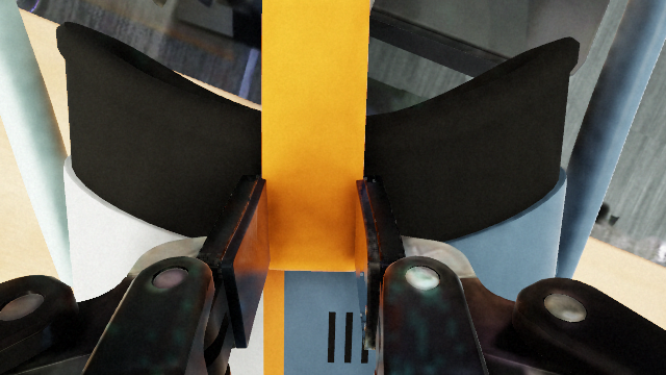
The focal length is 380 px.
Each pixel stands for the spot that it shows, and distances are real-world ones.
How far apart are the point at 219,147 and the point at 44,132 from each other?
6.5 centimetres

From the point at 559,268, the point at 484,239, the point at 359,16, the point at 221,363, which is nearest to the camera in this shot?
the point at 221,363

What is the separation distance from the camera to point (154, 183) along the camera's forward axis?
0.354 feet

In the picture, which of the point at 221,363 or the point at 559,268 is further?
the point at 559,268

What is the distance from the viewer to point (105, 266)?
11.3cm

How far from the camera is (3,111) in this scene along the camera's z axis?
111 millimetres

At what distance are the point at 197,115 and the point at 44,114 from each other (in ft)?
0.20

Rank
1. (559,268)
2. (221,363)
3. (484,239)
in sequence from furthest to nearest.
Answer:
(559,268), (484,239), (221,363)

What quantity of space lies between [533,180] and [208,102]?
0.10m

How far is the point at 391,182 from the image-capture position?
0.349 ft

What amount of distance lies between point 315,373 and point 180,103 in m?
0.09

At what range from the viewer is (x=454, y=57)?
47.4 cm

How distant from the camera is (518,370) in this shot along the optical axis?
51 millimetres

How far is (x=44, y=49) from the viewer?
293 mm

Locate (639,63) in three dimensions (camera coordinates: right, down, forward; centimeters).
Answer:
(8.6, -3.5, 10.7)

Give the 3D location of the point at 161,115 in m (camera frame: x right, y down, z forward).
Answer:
(-0.047, -0.020, 0.103)

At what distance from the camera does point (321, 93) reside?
89 mm

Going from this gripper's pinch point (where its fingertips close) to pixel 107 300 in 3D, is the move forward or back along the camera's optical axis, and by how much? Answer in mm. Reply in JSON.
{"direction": "back", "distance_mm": 42}

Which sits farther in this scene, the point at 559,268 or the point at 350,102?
the point at 559,268

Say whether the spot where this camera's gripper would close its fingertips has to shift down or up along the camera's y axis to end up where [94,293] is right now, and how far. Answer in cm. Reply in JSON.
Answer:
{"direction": "down", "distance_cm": 2.7}

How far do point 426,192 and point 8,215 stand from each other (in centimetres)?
35.8

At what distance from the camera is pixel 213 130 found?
103 mm

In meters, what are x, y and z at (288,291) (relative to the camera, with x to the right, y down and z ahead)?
(-0.013, 0.030, 0.109)

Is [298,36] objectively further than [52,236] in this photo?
No

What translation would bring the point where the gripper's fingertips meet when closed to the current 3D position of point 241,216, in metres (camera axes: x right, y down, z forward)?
(-0.013, 0.000, -0.024)

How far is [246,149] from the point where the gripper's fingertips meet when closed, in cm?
2.5
